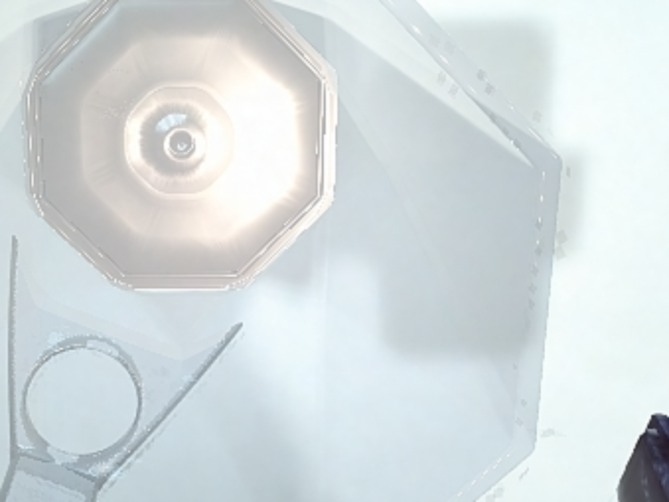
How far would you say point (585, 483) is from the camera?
24.4 centimetres

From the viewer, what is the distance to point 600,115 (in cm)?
22.2

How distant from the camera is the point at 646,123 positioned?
224 mm

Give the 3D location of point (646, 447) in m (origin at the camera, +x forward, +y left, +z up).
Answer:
(0.113, -0.030, -0.019)

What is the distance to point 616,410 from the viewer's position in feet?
0.79

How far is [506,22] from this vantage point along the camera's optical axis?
215 millimetres

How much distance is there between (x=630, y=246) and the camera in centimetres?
23.0

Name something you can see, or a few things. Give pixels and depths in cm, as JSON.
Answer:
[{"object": "clear plastic container", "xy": [89, 174], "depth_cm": 20.7}]

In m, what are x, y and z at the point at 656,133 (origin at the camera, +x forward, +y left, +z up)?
(0.225, -0.060, 0.022)

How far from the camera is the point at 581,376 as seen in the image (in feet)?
0.78

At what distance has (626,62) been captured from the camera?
0.22 m
